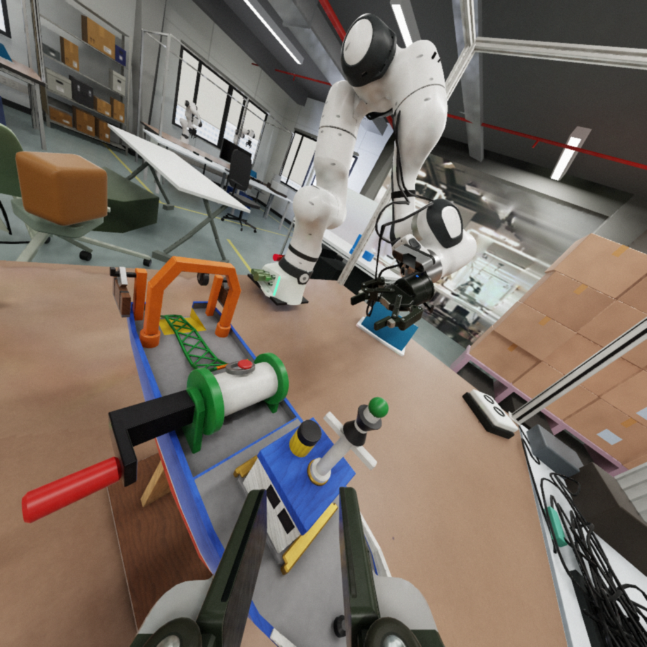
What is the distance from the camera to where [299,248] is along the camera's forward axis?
0.72m

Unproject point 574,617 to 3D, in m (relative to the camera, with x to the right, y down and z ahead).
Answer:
(0.486, 0.569, 0.425)

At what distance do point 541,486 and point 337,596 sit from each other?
906mm

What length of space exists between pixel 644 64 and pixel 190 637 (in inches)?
60.75

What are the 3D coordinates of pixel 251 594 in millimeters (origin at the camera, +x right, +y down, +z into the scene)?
(-22, 84, 68)

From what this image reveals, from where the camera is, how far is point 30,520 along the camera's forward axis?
0.330 feet

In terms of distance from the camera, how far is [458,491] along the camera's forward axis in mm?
537

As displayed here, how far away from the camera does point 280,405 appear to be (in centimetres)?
26.3

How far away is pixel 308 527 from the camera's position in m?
0.13

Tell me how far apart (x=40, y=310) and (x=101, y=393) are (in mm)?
239

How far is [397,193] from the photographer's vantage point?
585mm

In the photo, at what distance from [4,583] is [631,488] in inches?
53.77

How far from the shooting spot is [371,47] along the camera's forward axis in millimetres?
448

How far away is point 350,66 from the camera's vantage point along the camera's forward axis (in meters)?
0.48

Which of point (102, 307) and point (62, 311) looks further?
point (102, 307)

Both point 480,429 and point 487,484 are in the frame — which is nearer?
point 487,484

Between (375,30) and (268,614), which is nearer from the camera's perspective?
(268,614)
